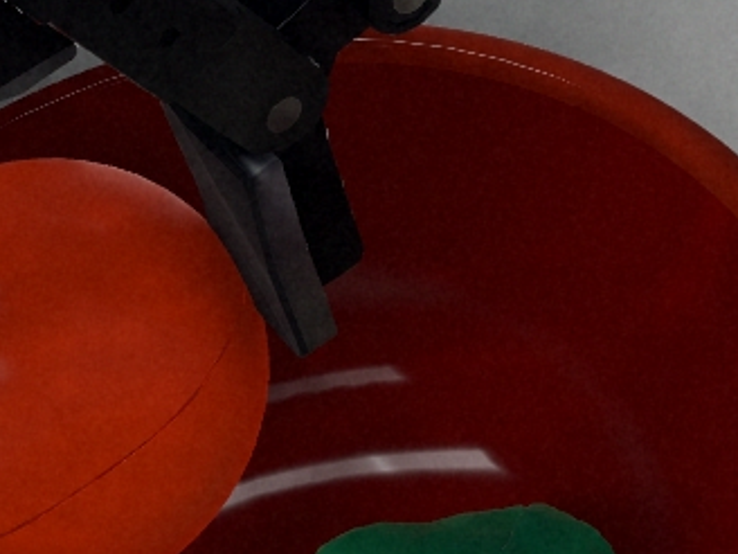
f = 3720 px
depth offset the point at [271, 386] relative to the point at [226, 433]: 0.074 meters
range offset the point at [302, 429] behind the point at [320, 59]: 0.101 meters
the point at [48, 325]/the point at [523, 483] closer to camera: The point at [48, 325]
measured depth of the point at [48, 489]: 0.432 meters
the point at [523, 483] ↔ the point at [226, 433] distance: 0.073 meters
